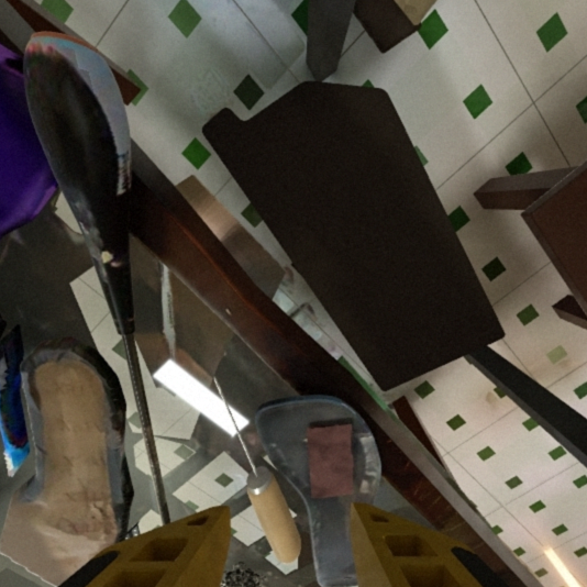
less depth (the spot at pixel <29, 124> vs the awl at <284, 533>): the spot at pixel <29, 124>
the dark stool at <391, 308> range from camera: 38.0 centimeters
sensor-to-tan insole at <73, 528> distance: 21.4 centimeters
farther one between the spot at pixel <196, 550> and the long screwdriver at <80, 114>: the long screwdriver at <80, 114>
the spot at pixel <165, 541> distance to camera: 7.8 centimeters
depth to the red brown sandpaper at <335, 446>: 18.4 centimeters
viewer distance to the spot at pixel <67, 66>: 11.0 centimeters
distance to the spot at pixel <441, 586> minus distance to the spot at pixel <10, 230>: -9.1 centimeters
